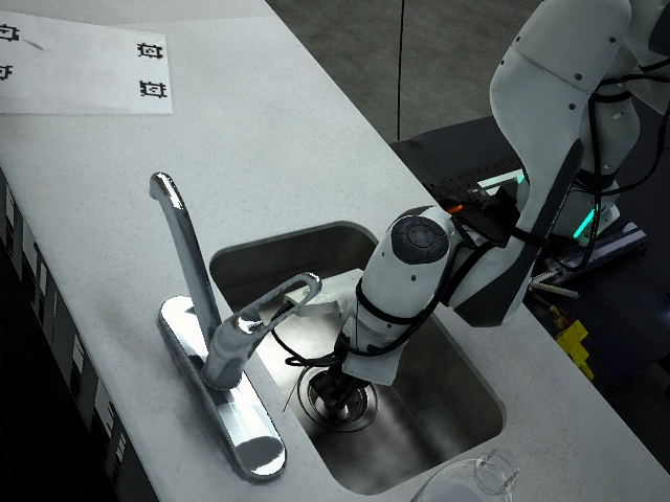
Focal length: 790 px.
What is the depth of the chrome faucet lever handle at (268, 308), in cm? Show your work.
True span ~ 13.9 cm
Opposite edges: (213, 361), (308, 272)
Apparent span = sqrt((308 - 213)**2 + (361 - 272)**2) = 130 px
Distance = focal length * true span / apparent span = 790 * 13.9 / 130 = 84.5 cm
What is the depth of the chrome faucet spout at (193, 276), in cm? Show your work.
True span ~ 25.6 cm
Opposite edges: (158, 171), (231, 387)
Apparent span = sqrt((231 - 158)**2 + (387 - 171)**2) = 228 px
Distance = focal length * true span / apparent span = 790 * 25.6 / 228 = 88.7 cm
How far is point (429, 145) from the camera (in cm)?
160.2
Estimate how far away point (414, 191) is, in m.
1.246
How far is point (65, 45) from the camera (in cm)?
123.4
